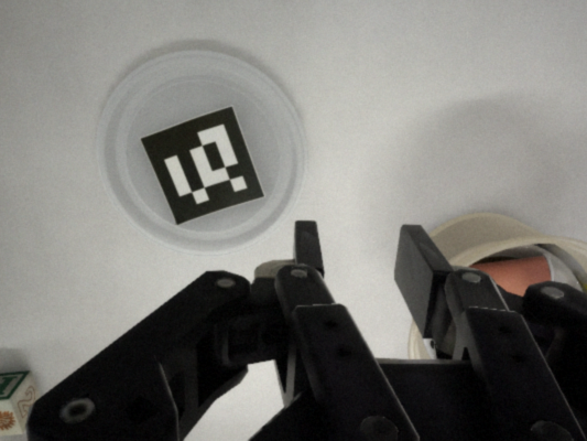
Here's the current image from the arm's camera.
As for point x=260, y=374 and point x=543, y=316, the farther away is point x=260, y=374.
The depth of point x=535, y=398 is 8.0 centimetres.
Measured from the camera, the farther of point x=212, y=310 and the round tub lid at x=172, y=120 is the round tub lid at x=172, y=120.
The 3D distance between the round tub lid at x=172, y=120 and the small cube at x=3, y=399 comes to 21.2 centimetres.
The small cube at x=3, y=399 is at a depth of 31.4 centimetres.
